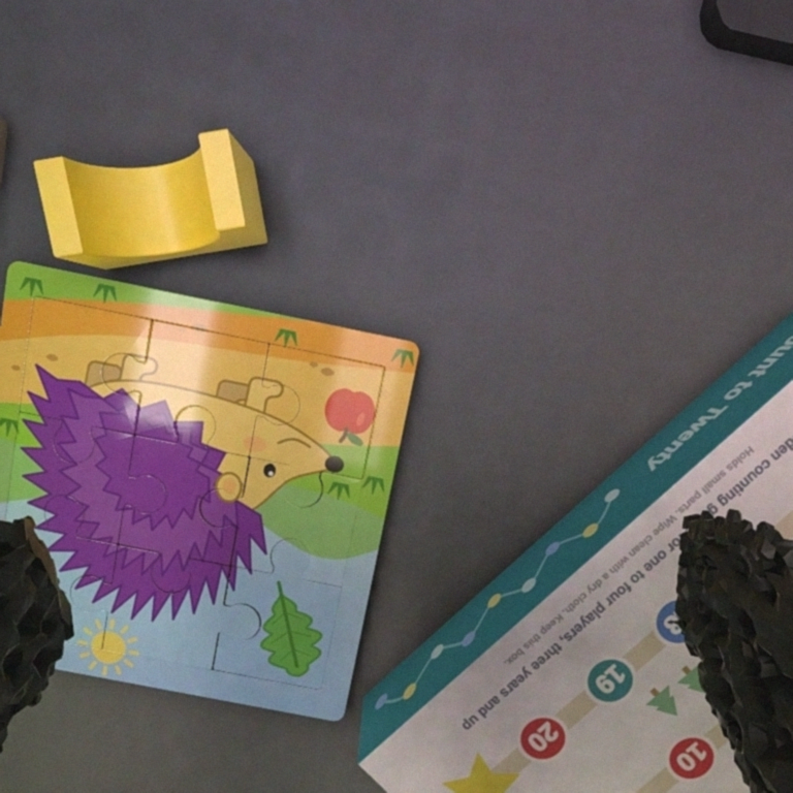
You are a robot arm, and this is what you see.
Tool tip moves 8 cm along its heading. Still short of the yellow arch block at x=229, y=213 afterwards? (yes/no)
yes

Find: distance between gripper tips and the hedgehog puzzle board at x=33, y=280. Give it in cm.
17.8 cm

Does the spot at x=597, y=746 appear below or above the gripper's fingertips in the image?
below

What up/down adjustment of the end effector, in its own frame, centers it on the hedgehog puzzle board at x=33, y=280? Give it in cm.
2.8 cm up

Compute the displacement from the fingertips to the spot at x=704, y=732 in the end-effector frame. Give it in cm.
10.1 cm right; 11.0 cm down; 7.6 cm forward

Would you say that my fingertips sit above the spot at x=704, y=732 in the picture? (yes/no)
yes

